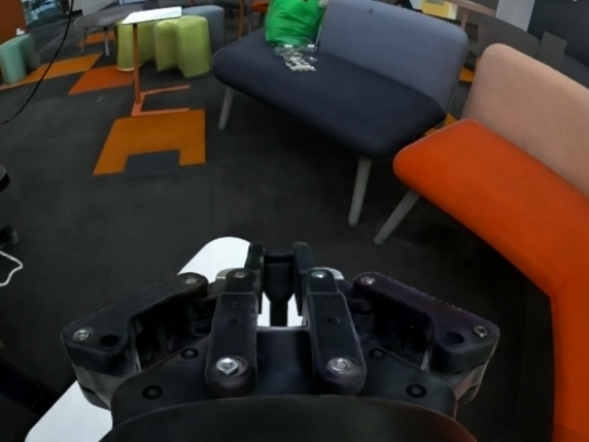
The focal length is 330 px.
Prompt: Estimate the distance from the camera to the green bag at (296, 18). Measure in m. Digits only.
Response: 1.5

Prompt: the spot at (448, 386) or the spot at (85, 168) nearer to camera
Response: spot at (448, 386)

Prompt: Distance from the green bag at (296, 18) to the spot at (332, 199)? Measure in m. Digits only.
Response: 1.0

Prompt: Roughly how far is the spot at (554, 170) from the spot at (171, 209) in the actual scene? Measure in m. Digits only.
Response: 1.6

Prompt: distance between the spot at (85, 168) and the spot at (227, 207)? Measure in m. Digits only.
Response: 0.9

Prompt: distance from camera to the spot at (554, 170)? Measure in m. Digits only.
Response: 1.0

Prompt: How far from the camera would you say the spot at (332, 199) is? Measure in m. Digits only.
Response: 1.5

